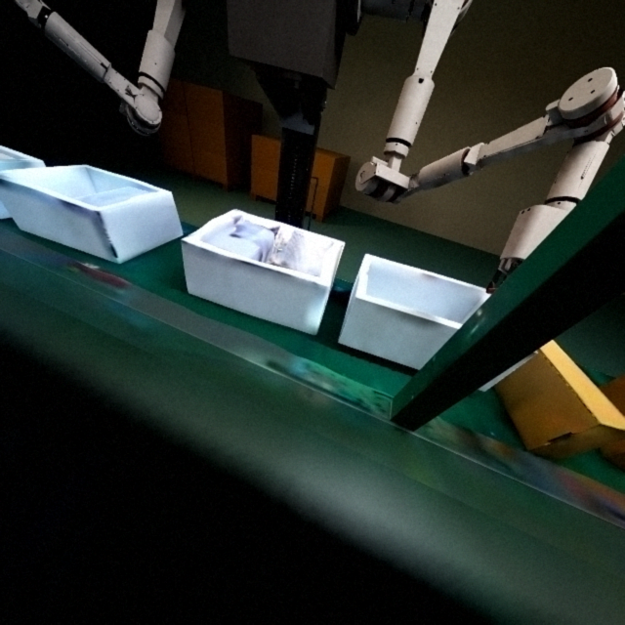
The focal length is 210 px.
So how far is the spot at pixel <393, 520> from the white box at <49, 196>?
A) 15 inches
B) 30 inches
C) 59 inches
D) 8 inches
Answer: B
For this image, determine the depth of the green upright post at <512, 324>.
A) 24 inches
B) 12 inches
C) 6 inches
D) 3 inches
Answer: C
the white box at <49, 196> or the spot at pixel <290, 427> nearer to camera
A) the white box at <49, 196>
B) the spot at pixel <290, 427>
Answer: B
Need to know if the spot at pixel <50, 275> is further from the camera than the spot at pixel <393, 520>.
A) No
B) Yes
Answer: B
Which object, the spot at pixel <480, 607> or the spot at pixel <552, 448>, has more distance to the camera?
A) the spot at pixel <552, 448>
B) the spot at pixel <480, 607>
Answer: A
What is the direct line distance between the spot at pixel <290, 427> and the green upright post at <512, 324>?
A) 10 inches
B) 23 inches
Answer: A
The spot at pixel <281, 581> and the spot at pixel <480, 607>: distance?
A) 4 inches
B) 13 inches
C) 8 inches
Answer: C
